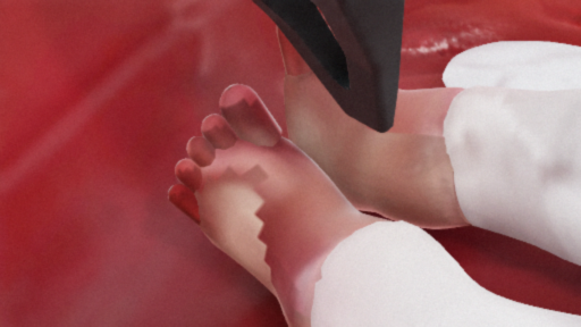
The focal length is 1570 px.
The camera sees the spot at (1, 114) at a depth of 47.4 cm.
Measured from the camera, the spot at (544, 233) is 44.6 cm away.
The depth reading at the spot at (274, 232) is 44.9 cm.
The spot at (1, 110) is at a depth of 47.5 cm.
